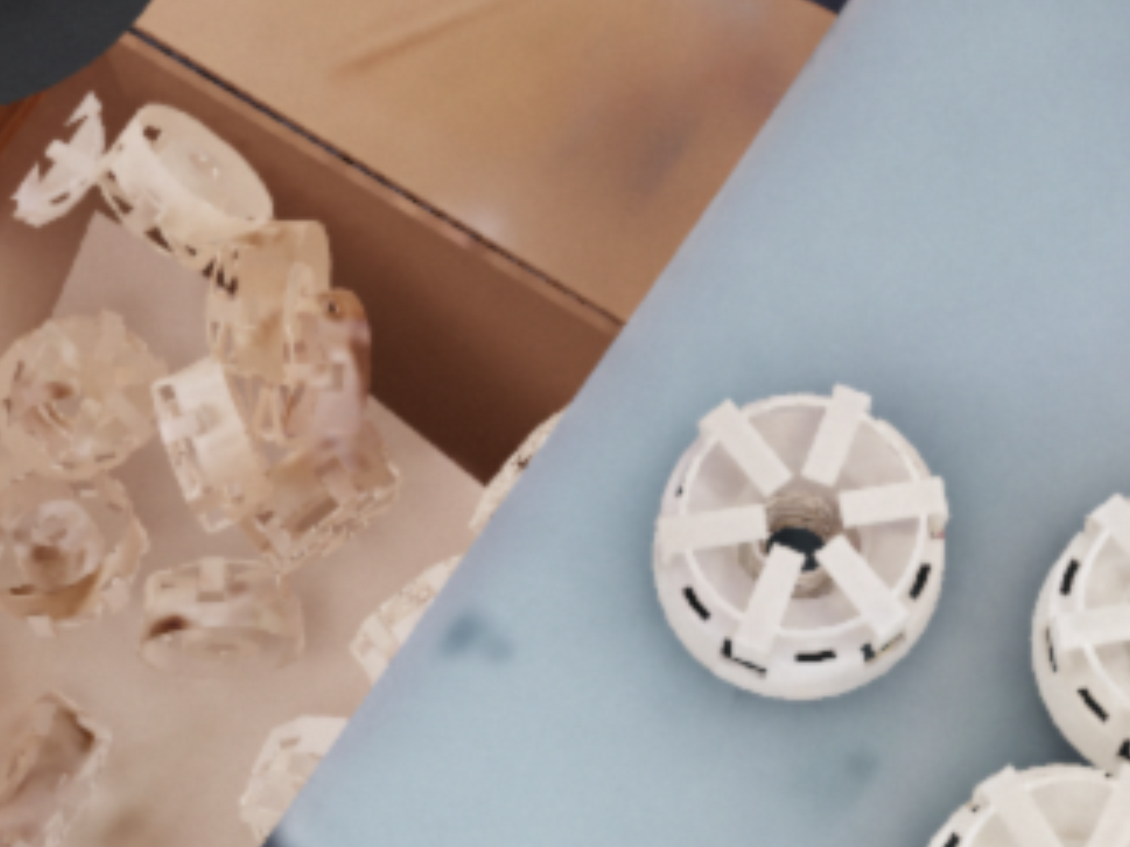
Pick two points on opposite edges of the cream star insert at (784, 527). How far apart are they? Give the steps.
True size ≈ 6.3 cm
Edge pixels: (661, 546), (944, 503)
Size in pixels = √((944 − 661)² + (546 − 503)²) = 286 px
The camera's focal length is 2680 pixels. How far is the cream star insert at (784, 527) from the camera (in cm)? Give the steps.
Depth = focal length × true size / size in pixels = 2680 × 6.3 / 286 = 59.0 cm
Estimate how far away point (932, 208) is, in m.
0.655
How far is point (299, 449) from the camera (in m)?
1.052
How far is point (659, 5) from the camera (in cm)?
109.3
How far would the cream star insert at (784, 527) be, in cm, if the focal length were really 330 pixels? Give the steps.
Depth = focal length × true size / size in pixels = 330 × 6.3 / 286 = 7.3 cm
